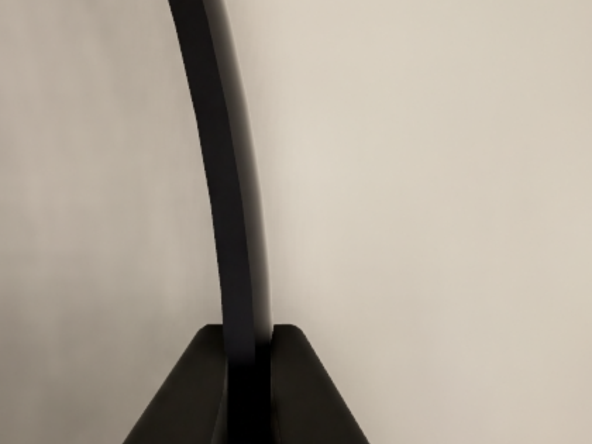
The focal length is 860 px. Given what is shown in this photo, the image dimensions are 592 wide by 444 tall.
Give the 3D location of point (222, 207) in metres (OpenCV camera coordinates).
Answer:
(-0.007, -0.001, 0.082)

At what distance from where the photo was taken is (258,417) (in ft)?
0.284

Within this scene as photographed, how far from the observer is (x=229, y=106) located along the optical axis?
0.266ft

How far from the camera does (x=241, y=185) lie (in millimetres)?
82

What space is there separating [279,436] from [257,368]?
0.058 feet

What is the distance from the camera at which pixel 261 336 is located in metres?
0.086

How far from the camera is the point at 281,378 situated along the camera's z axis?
78mm

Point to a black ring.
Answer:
[229, 92]

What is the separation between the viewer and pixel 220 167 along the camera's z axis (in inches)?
3.21

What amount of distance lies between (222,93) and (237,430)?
0.110 ft

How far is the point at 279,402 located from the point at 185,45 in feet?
0.110

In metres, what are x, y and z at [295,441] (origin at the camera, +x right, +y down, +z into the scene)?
(0.000, 0.017, 0.067)

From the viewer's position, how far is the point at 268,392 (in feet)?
0.287

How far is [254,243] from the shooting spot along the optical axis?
8.4cm

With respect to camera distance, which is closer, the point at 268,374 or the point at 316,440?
the point at 316,440

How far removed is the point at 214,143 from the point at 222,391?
0.023m
